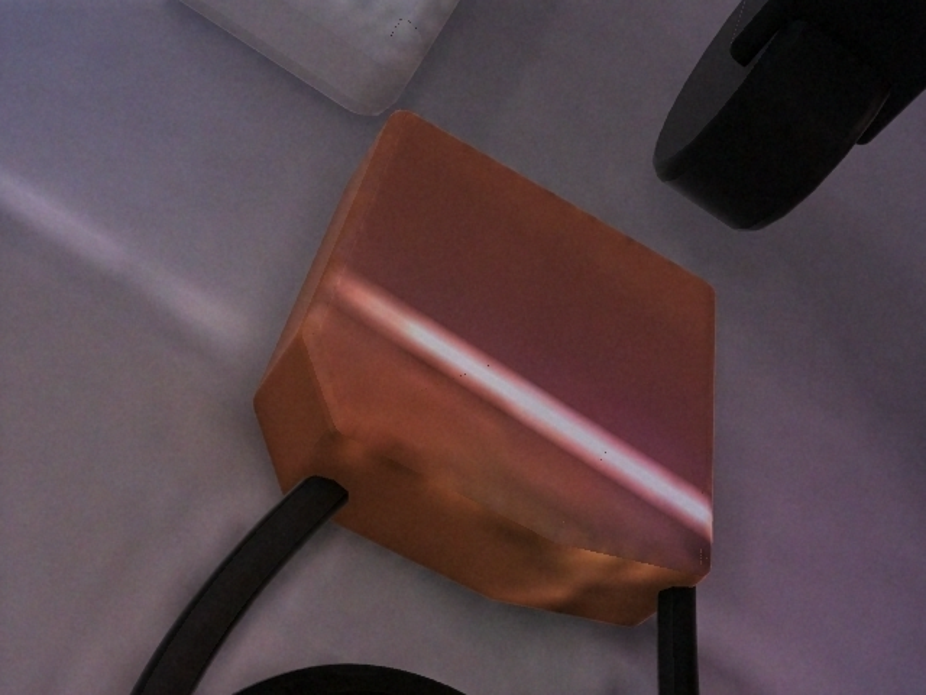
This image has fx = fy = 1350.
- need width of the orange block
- 9.4 cm
